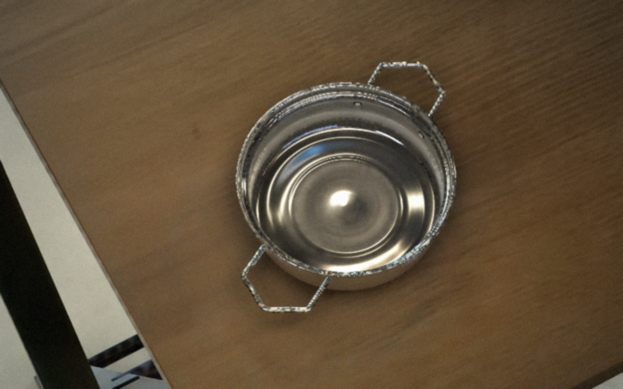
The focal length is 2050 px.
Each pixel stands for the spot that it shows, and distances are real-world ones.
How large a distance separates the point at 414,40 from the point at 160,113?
129 millimetres

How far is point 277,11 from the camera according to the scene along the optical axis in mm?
1005

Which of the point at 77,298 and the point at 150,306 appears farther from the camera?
the point at 77,298

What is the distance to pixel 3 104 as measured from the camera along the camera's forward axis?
179.5cm

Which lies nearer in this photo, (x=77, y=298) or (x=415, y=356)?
(x=415, y=356)

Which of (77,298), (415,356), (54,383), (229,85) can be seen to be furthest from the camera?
(77,298)

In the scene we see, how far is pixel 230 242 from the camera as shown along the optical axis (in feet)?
3.106

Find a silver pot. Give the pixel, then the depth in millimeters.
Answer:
(317, 205), 953 millimeters

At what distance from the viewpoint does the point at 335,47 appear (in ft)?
3.264

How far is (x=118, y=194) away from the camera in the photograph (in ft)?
3.146

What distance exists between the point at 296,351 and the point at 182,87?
0.149 metres

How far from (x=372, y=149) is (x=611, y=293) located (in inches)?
5.17

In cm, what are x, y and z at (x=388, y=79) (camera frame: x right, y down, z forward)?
(3.7, -5.6, 98.6)

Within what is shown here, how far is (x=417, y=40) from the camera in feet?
3.269

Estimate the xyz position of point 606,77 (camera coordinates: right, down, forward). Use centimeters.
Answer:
(14.2, -5.6, 98.5)

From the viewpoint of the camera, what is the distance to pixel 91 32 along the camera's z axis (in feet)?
3.284

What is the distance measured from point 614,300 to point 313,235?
0.141 m

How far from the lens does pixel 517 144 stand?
96.9 cm
